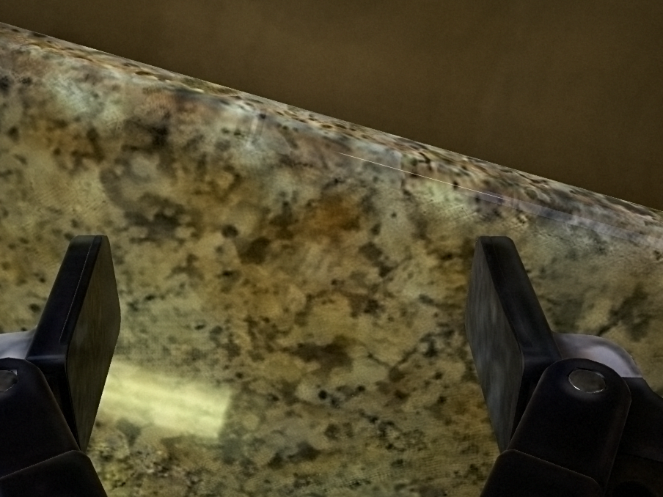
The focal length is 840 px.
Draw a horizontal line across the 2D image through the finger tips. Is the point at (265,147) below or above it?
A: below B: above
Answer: B
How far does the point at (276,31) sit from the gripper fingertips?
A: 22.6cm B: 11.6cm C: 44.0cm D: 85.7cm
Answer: A
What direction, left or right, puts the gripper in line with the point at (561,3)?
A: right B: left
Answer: A
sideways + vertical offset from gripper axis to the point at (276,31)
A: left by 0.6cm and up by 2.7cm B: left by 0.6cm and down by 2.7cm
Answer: B
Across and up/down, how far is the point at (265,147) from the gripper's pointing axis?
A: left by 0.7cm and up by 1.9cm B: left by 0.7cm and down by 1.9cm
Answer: B
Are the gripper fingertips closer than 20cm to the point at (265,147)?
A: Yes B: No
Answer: A
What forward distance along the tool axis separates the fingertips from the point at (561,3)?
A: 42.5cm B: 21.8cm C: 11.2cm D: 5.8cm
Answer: B
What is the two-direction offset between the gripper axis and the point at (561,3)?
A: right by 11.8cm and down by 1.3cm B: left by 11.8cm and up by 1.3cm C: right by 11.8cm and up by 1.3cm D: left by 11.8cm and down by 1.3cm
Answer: A
